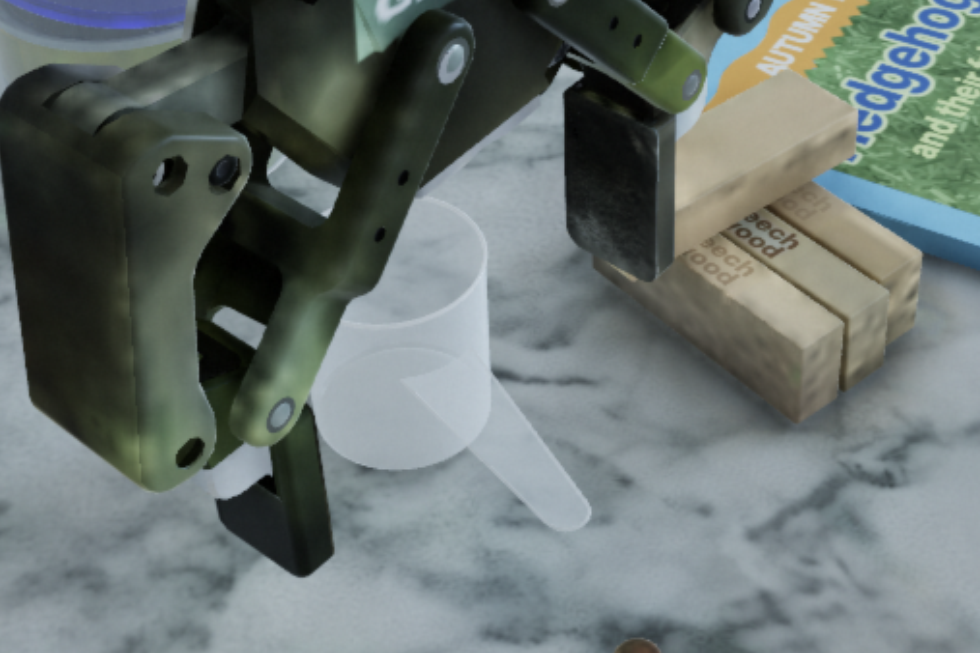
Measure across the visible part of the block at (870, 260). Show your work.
True size: about 4.2 cm
Edge pixels: (803, 185), (916, 312)
Size in pixels = sqrt((916 - 803)^2 + (312 - 185)^2) = 170 px
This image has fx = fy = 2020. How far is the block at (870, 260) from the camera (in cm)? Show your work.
Depth = focal length * true size / size in pixels = 2020 * 4.2 / 170 = 49.9 cm
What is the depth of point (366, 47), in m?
0.287
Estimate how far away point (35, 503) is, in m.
0.481
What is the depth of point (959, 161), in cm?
54.1
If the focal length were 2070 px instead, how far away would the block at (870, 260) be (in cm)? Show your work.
Depth = focal length * true size / size in pixels = 2070 * 4.2 / 170 = 51.1 cm
